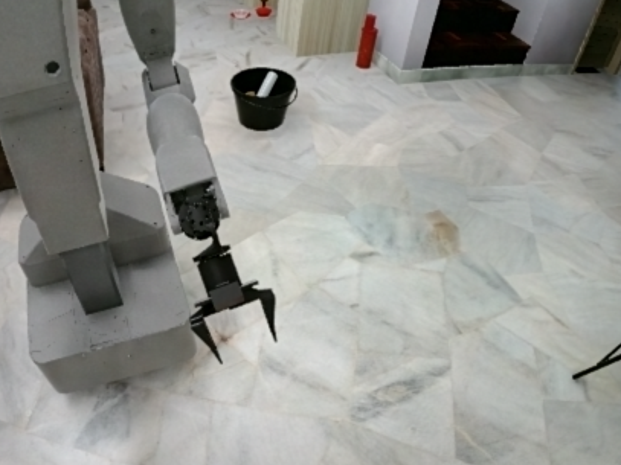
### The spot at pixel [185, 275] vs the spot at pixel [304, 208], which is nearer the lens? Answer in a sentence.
That would be the spot at pixel [185, 275].

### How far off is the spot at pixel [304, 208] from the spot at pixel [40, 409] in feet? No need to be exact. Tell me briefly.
~4 feet

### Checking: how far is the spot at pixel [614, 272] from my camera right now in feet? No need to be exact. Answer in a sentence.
It's about 6 feet away.

